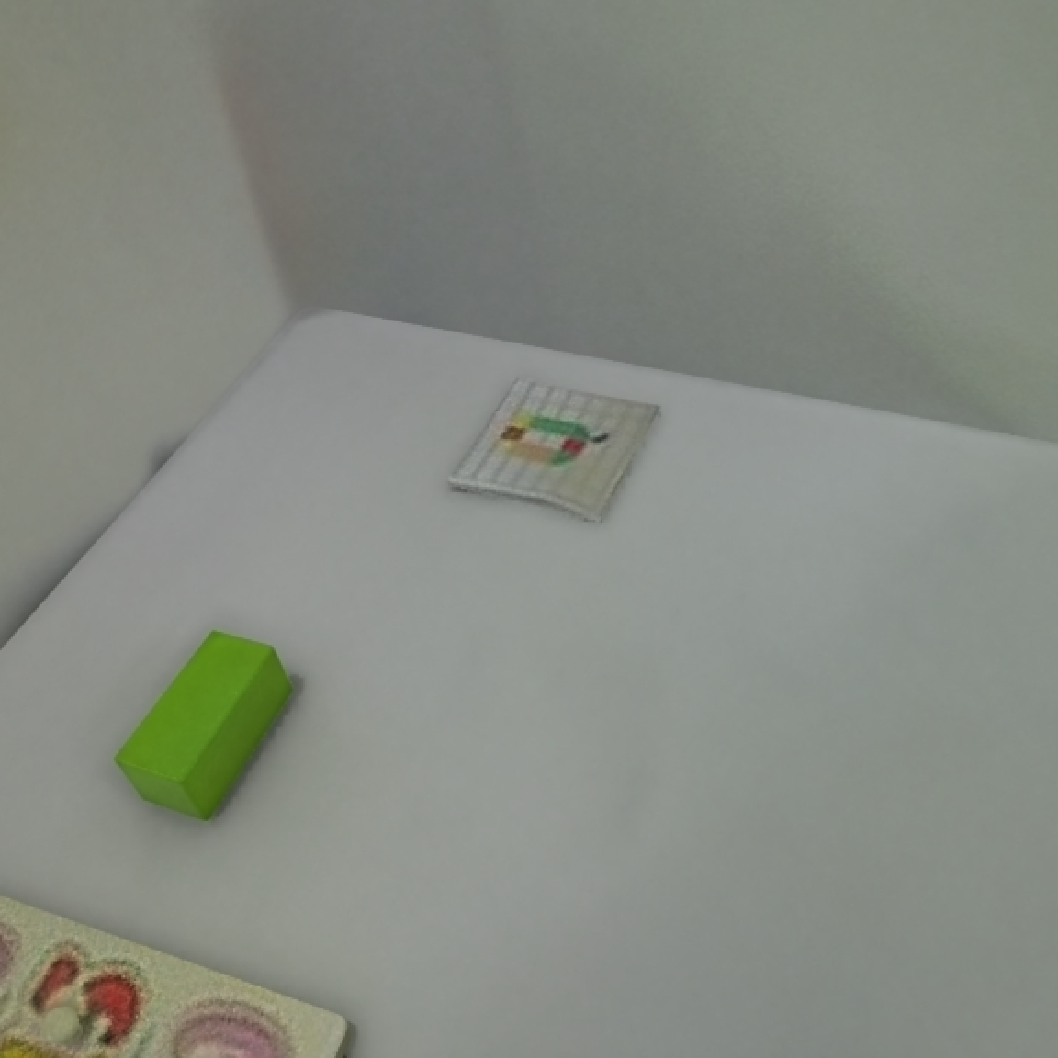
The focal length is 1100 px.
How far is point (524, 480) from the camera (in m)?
0.522
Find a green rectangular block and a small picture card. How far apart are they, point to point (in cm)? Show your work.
Green rectangular block: at (217, 713), depth: about 40.4 cm
Small picture card: at (522, 450), depth: about 53.6 cm
Difference in the image plane: about 14.5 cm
Depth difference = 53.6 - 40.4 = 13.2 cm
Distance = sqrt(difference in the image plane^2 + depth difference^2) = sqrt(14.5^2 + 13.2^2) = 19.6 cm
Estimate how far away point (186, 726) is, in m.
0.401
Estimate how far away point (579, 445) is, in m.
0.537
